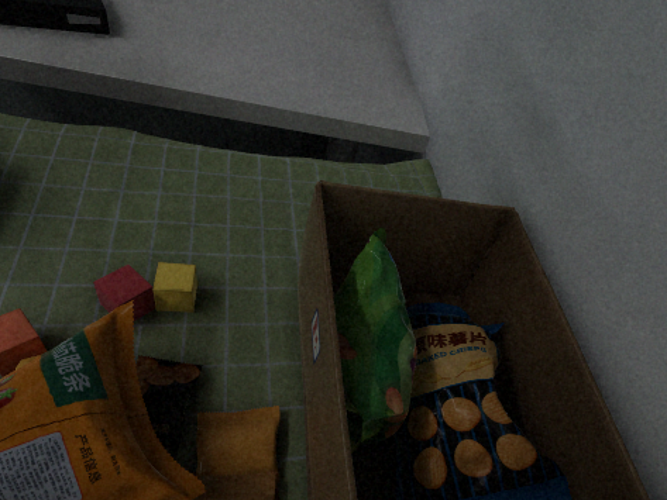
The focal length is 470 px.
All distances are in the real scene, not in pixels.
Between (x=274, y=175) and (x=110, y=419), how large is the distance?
1.351 ft

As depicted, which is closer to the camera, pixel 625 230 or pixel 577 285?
pixel 625 230

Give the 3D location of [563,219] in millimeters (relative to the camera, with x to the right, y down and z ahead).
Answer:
(217, -28, 422)

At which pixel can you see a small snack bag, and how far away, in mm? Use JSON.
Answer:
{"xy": [240, 430], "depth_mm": 405}

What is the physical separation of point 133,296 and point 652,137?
0.453 metres

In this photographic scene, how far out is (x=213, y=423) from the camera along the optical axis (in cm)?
41.3

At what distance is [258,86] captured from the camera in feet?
2.495

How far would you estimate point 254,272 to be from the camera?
1.778 ft

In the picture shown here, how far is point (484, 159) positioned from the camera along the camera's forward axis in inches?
23.07

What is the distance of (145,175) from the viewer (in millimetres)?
618

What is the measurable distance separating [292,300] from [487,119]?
33.2 cm

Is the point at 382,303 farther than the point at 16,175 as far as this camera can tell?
No

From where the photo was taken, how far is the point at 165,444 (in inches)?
15.56

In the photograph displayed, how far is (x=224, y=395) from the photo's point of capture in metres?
0.436

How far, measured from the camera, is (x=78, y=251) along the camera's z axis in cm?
52.0

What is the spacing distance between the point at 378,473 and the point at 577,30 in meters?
0.444

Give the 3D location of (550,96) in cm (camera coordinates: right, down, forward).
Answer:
(21.9, -15.1, 46.2)

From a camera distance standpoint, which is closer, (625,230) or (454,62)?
(625,230)
